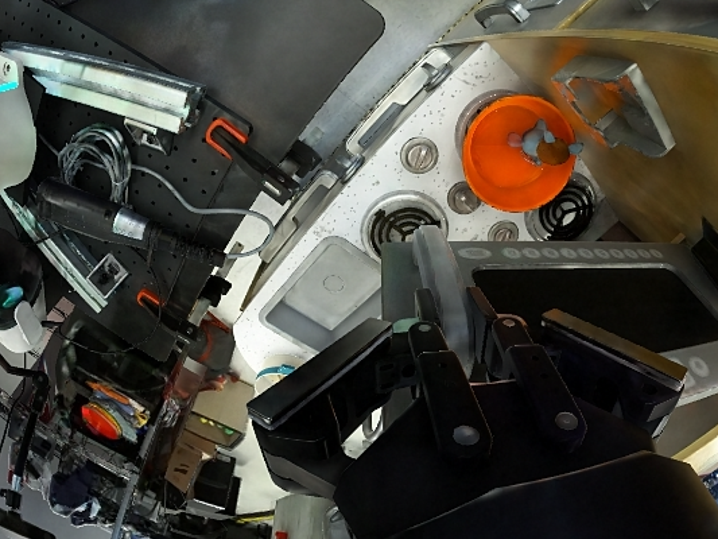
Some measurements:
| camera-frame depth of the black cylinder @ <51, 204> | 29 centimetres |
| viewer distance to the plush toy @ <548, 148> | 37 centimetres |
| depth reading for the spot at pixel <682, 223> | 23 centimetres |
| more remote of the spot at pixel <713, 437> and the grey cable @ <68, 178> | the grey cable @ <68, 178> |
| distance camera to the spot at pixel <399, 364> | 12 centimetres |
